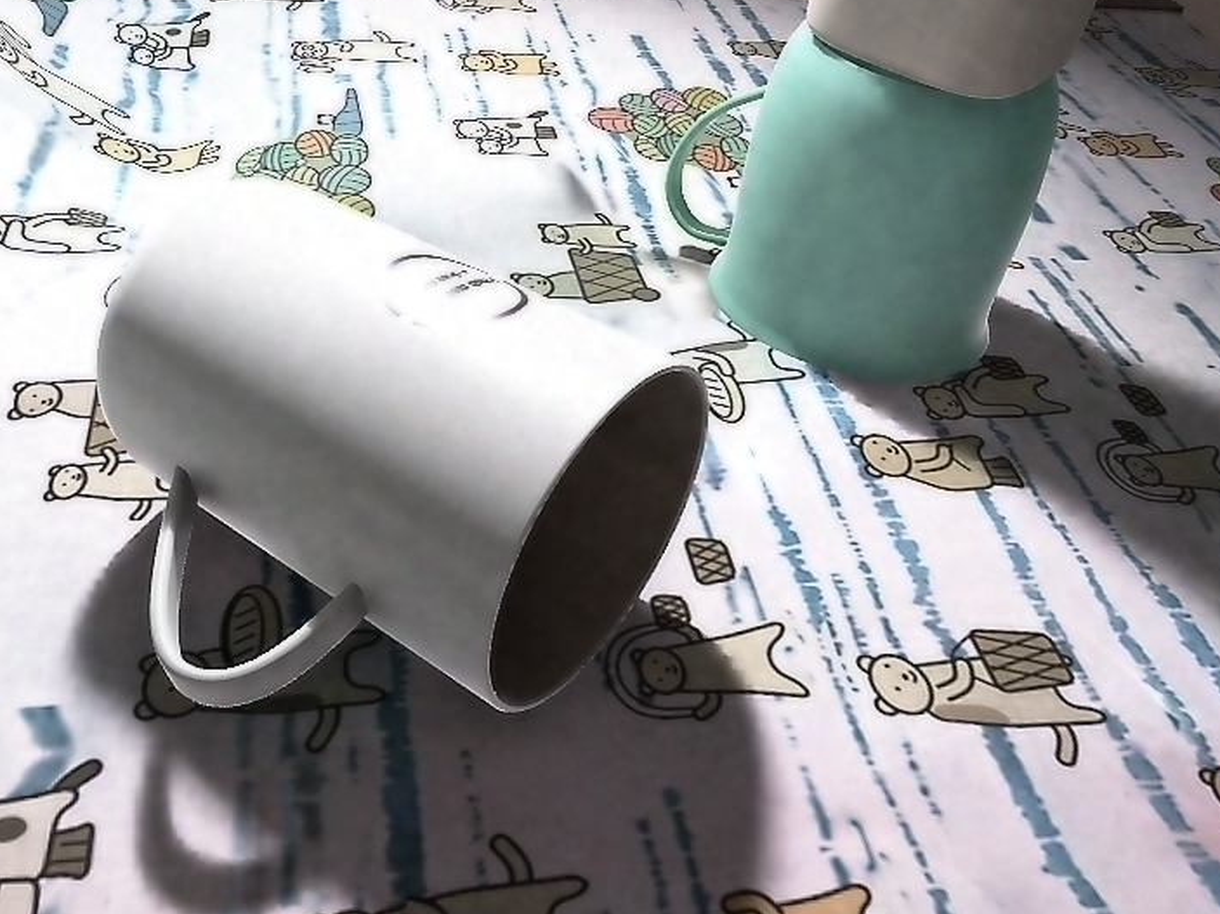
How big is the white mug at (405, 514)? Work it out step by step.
Real span ≈ 12.9 cm
Edge pixels: (95, 373), (626, 616)
Span in pixels = √((626 − 95)² + (616 − 373)²) = 584 px
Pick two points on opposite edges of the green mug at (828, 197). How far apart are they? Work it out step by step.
Real span ≈ 11.7 cm
Edge pixels: (670, 162), (1020, 240)
Span in pixels = √((1020 − 670)² + (240 − 162)²) = 359 px
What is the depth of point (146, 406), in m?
0.25
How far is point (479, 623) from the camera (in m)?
0.21
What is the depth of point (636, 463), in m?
0.28
